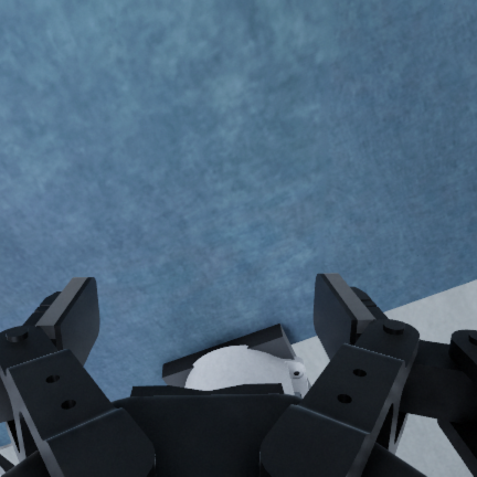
Query: How far must I push the gripper forward so the fingertips line up with the point at x=293, y=327? Reply in plain English.
Result: Roughly 0.357 meters ahead of the tips.
Query: The gripper must shift which way to line up with the point at x=331, y=21, left or right? Reply in plain English.
Result: Right, as far as I can tell.
Query: What lateral offset do the fingertips have to make up to be aligned with the point at x=152, y=256? Reply in plain English.
Result: 0.061 meters left.
Query: Which way and how far, horizontally and vertically, to line the fingers up with the point at x=293, y=327? Reply in plain English.
Result: Slide 0.113 meters right and 0.209 meters down.
Query: How far forward, along the gripper's axis, is the point at x=331, y=21 from the tips of the jaws? Reply in plain English.
Result: Approx. 0.266 meters.
